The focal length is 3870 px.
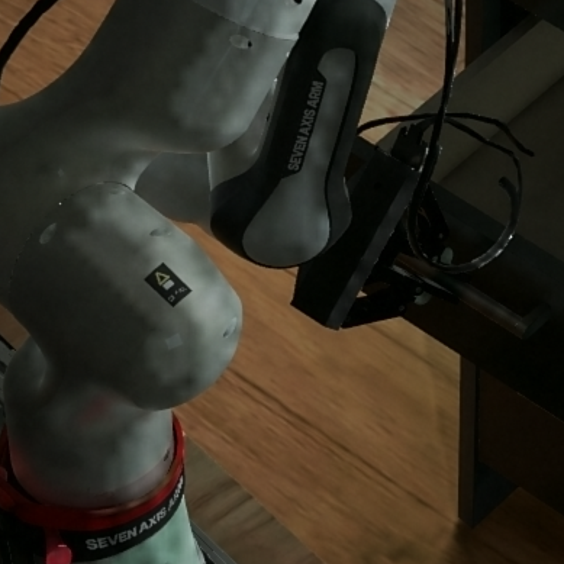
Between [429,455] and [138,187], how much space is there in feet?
3.365

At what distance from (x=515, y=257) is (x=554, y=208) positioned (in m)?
0.205

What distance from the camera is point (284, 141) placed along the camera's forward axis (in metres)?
2.664

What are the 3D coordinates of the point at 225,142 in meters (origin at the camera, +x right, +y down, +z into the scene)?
(-0.035, -0.086, 2.404)

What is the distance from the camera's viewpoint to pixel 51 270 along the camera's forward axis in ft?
7.862

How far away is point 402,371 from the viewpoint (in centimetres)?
384.7

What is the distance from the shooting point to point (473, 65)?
3.167 meters

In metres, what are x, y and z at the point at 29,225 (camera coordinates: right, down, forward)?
(-0.157, -0.035, 2.410)

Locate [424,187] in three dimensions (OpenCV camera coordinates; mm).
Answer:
(94, -62, 2559)

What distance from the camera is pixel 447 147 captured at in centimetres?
318.4

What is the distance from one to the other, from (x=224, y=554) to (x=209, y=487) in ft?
0.317

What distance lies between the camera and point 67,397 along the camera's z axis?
2448mm

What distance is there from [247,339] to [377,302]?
2.910ft

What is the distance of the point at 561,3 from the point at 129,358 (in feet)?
2.813

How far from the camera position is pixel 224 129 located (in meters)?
2.390

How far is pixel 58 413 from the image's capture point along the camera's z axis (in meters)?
2.474

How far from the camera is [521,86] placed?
10.601ft
